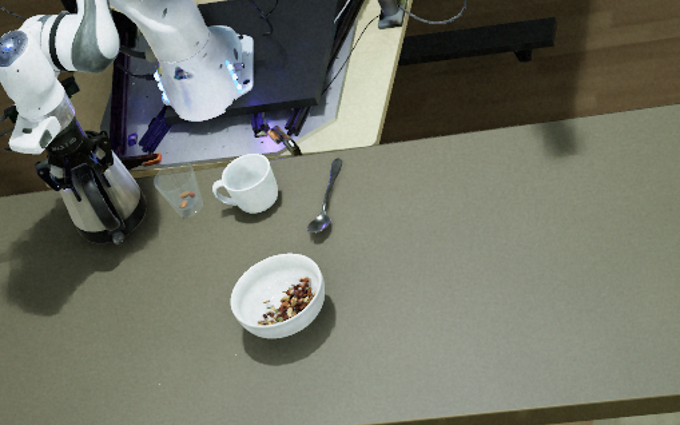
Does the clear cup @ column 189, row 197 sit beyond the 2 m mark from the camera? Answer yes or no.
Yes.
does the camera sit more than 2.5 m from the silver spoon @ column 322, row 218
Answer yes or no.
Yes.
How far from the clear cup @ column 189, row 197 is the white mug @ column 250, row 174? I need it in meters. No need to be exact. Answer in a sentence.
A straight line from the white mug @ column 250, row 174 to the clear cup @ column 189, row 197 would be 0.1 m long.
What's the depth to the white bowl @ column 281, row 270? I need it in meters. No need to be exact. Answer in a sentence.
The white bowl @ column 281, row 270 appears at a camera distance of 4.2 m.
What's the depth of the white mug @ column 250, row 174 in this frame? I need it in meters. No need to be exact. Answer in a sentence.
From where the picture was taken, the white mug @ column 250, row 174 is about 4.5 m away.
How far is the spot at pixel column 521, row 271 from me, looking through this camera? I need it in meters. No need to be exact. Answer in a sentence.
The distance from the camera to the spot at pixel column 521, row 271 is 4.1 m.
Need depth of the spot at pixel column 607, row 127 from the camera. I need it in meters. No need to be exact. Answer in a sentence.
From the viewpoint of this photo, the spot at pixel column 607, row 127 is 4.3 m away.
